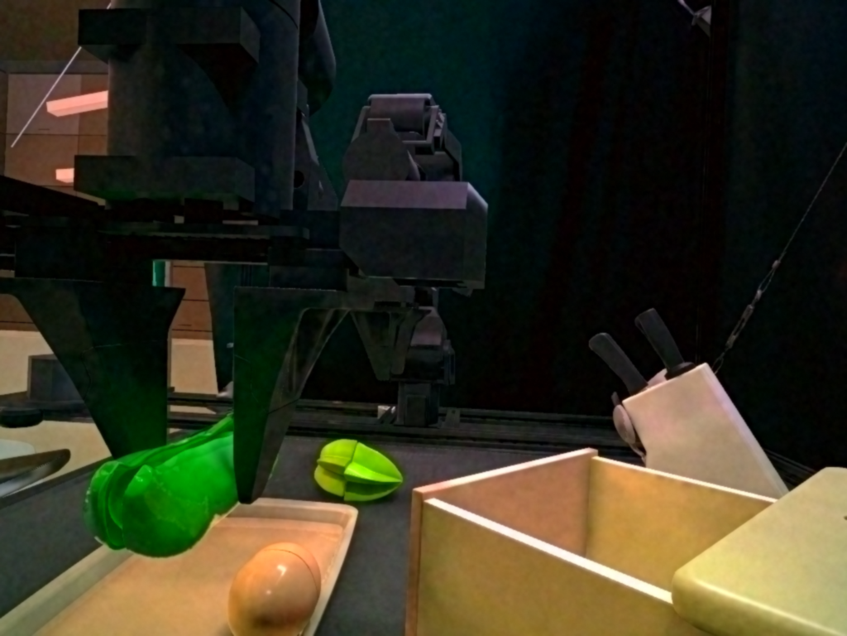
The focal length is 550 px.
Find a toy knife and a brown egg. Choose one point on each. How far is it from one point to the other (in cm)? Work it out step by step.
Toy knife: pixel (633, 383), depth ≈ 44.2 cm
Brown egg: pixel (256, 597), depth ≈ 24.8 cm
Gap in the image plane ≈ 25.4 cm
Depth gap = 44.2 - 24.8 = 19.4 cm
Distance = sqrt(gap in the image plane^2 + depth gap^2) = sqrt(25.4^2 + 19.4^2) = 32.0 cm
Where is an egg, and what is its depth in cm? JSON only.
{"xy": [311, 561], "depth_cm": 28.1}
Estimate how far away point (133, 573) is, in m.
0.333
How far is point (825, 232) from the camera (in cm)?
60.2
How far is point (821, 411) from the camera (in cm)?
59.4
